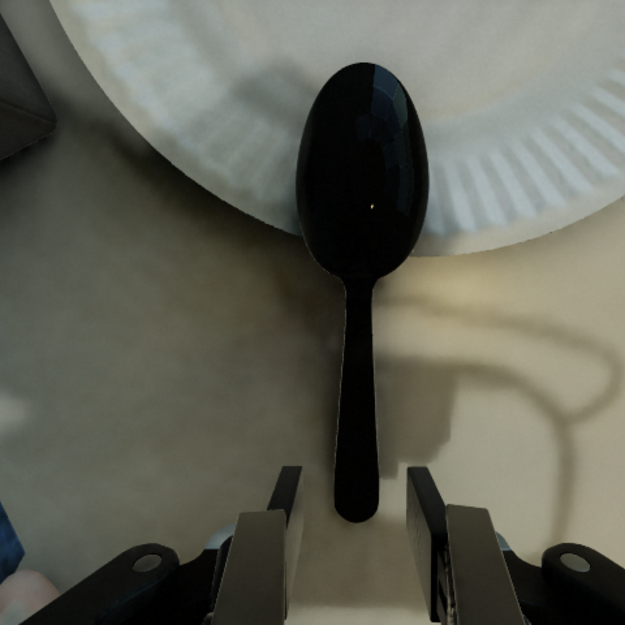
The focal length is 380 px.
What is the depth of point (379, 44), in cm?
12.2
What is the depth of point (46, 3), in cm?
12.1
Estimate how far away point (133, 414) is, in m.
0.147
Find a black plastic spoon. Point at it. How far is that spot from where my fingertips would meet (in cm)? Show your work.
Where the fingertips would meet: pixel (355, 495), depth ≈ 12.8 cm
Black plastic spoon: pixel (378, 150), depth ≈ 9.7 cm
Forward = object depth - fingertip depth = 9.7 - 12.8 = -3.1 cm
Right of the fingertips ≈ 0.5 cm
Down from the fingertips ≈ -10.3 cm
Total distance = sqrt(forward^2 + right^2 + down^2) = sqrt((-3.1)^2 + 0.5^2 + (-10.3)^2) = 10.8 cm
